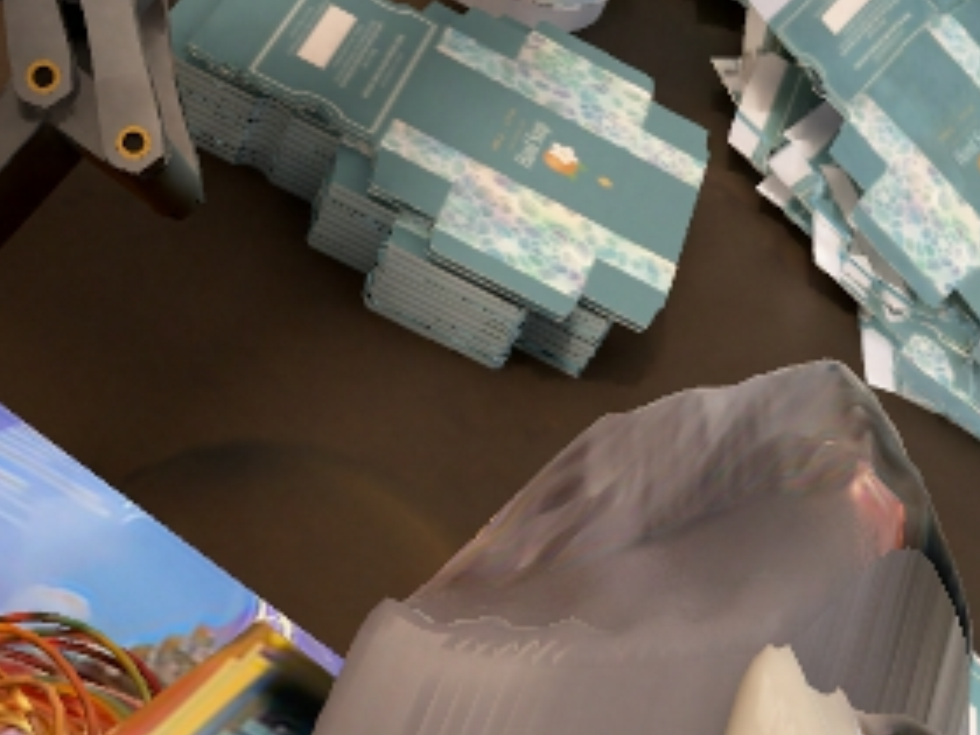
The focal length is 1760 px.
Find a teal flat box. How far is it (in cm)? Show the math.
Location: (565, 152)
Endpoints: (220, 1), (685, 234)
Apparent size = √((685 - 220)² + (234 - 1)²) = 520 px
Physical size ≈ 16.1 cm
Distance = focal length · physical size / apparent size = 1760 · 16.1 / 520 = 54.5 cm
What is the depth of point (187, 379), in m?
0.480
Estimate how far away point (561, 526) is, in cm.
30.0
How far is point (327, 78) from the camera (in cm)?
54.1
